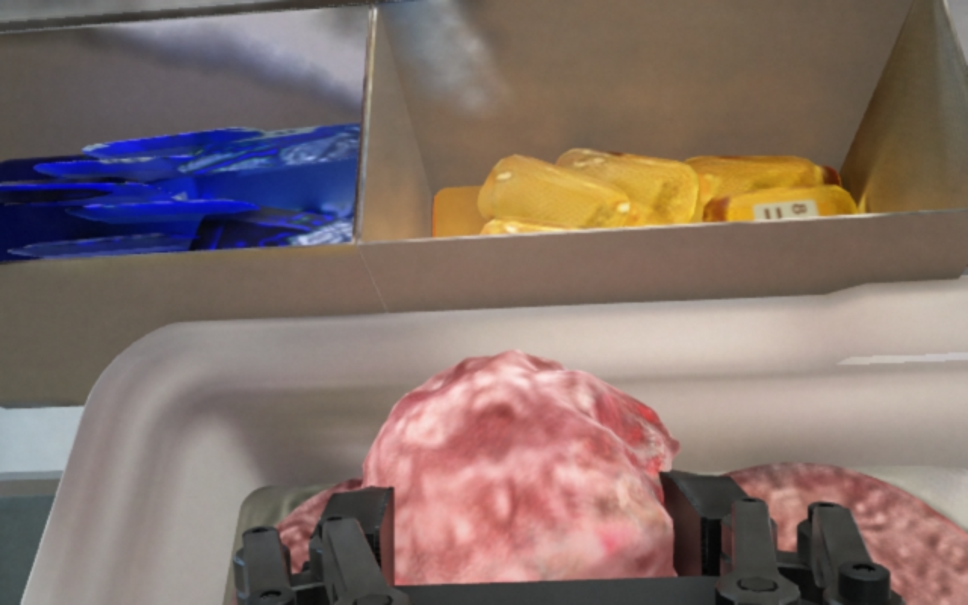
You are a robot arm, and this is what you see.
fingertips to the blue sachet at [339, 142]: left: 0.067 m / up: 0.097 m / forward: 0.139 m
